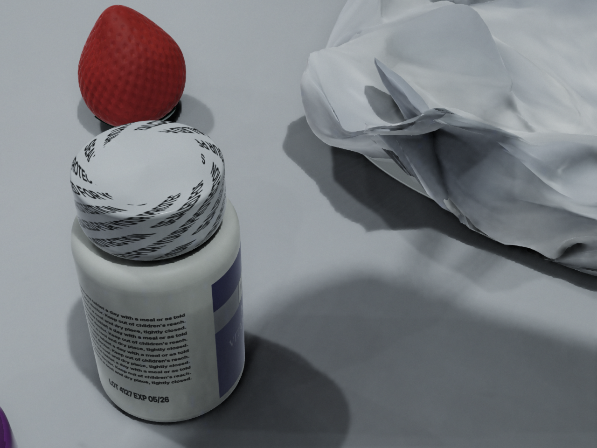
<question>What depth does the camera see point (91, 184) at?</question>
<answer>223 millimetres.</answer>
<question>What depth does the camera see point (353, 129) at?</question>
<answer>312 millimetres.</answer>
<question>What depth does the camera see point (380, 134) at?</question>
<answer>303 millimetres.</answer>
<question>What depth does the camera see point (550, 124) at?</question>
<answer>384 millimetres.</answer>
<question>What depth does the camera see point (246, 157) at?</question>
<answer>365 millimetres.</answer>
